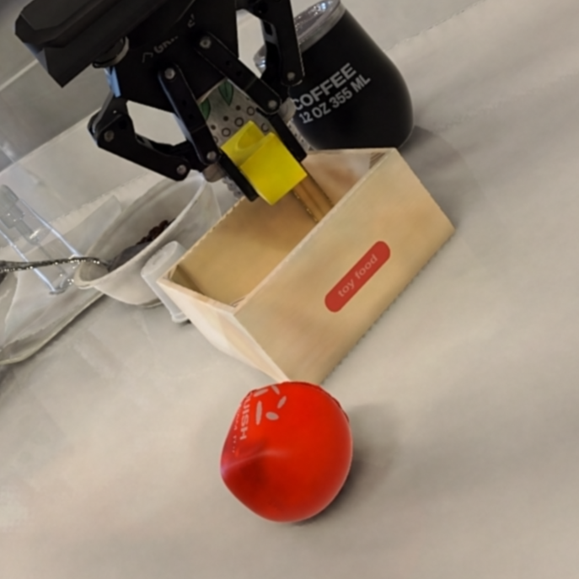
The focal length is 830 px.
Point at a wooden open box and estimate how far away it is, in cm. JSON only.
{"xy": [346, 220], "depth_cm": 45.5}
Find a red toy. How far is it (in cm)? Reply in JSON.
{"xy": [269, 463], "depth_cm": 34.5}
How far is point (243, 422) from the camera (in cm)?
36.7
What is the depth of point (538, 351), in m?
0.360
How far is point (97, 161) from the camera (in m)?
1.165
